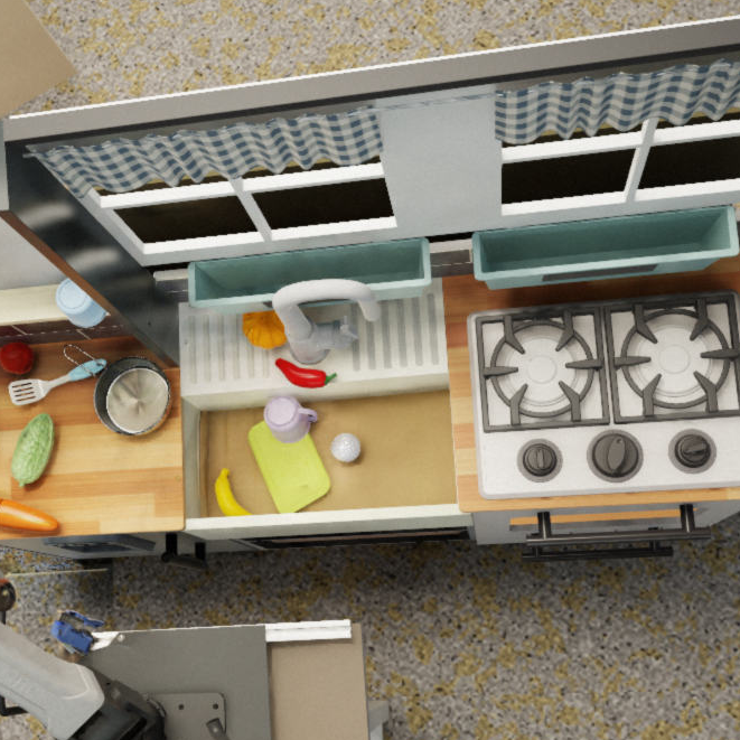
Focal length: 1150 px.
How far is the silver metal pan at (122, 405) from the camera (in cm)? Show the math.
Actual size: about 8.7 cm
Edge pixels: (92, 397), (155, 363)
Apparent size = sqrt((155 - 92)^2 + (397 - 363)^2) = 72 px
Distance = focal length * actual size / apparent size = 1150 * 8.7 / 72 = 139.0 cm
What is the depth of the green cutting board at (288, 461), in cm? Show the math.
Actual size: about 7.5 cm
Edge pixels: (262, 473), (316, 449)
Apparent size = sqrt((316 - 262)^2 + (473 - 449)^2) = 59 px
Distance = focal length * actual size / apparent size = 1150 * 7.5 / 59 = 146.2 cm
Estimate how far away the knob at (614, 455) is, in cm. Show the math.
Actual size: about 4.8 cm
Edge pixels: (592, 455), (638, 455)
Apparent size = 638 - 592 = 46 px
Distance = focal length * actual size / apparent size = 1150 * 4.8 / 46 = 120.0 cm
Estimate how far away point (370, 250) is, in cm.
123.1
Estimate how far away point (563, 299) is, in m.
1.313
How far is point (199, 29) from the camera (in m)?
2.077
